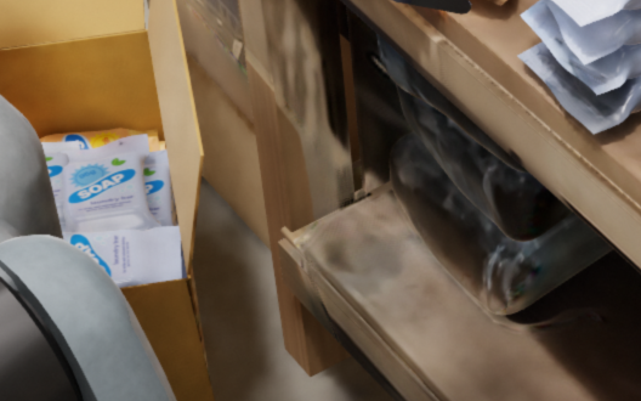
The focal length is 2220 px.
What depth does the camera see the point at [595, 99] at? Tell me briefly. Answer: It's 1.35 m away.
Need depth of the point at [606, 46] from the camera. Tell me briefly. Answer: It's about 1.31 m away.
Which of these is closer to the viewer: the point at [96, 165] or the point at [26, 159]? Tell me briefly. Answer: The point at [26, 159].
